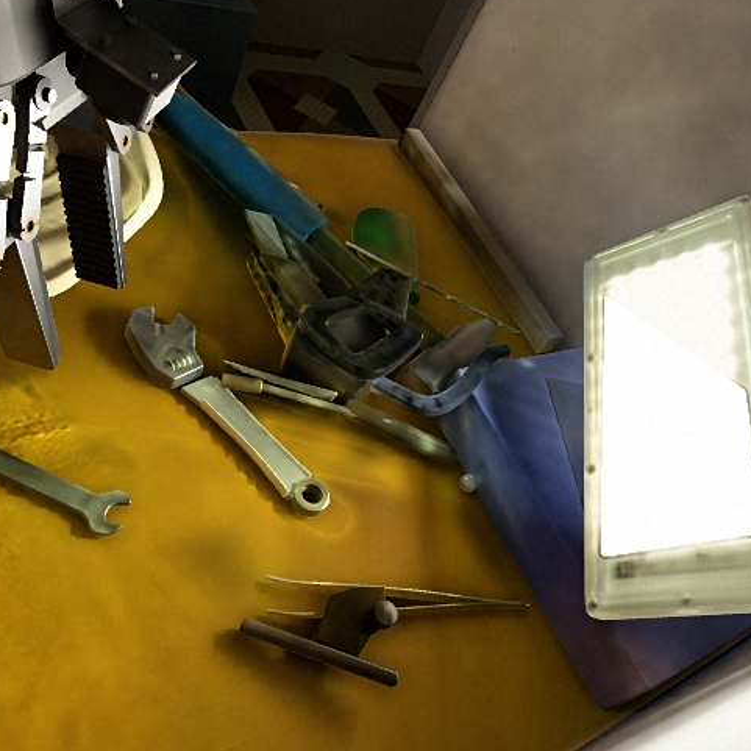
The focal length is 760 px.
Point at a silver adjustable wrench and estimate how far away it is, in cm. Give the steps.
Location: (274, 464)
Endpoints: (195, 382), (323, 510)
Size in pixels = √((323 - 195)² + (510 - 382)²) = 181 px
Actual size ≈ 10.2 cm
Depth = focal length · actual size / size in pixels = 760 · 10.2 / 181 = 42.8 cm
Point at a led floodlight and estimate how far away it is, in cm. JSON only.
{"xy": [722, 512], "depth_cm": 36.5}
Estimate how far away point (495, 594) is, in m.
0.430
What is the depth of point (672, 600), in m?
0.363
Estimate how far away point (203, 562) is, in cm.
37.1
